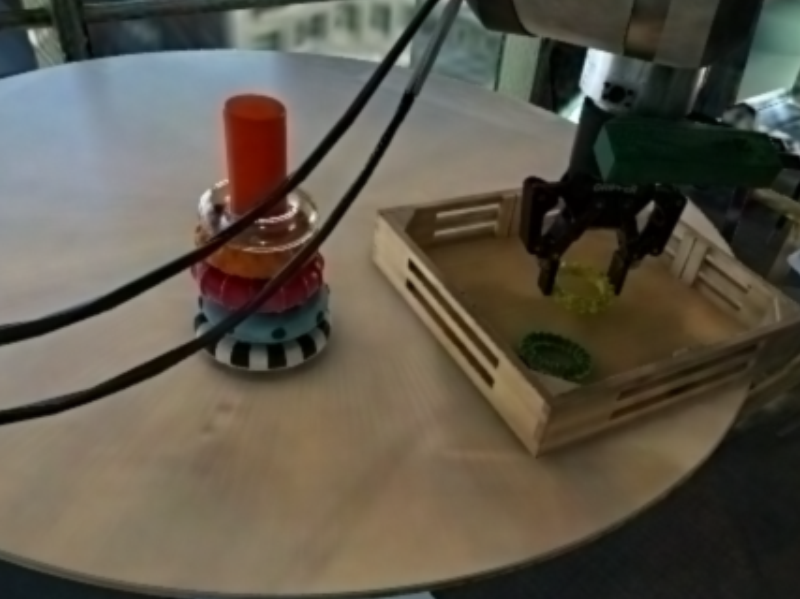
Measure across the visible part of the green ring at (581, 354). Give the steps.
True size ≈ 6.4 cm
Edge pixels: (519, 341), (589, 369)
Apparent size = √((589 − 519)² + (369 − 341)²) = 75 px
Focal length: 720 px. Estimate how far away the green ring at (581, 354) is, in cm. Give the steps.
Distance from the camera = focal length × true size / apparent size = 720 × 6.4 / 75 = 61.4 cm
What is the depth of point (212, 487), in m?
0.476
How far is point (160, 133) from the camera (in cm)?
82.5
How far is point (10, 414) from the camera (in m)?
0.202
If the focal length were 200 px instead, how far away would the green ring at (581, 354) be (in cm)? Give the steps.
Distance from the camera = focal length × true size / apparent size = 200 × 6.4 / 75 = 17.1 cm
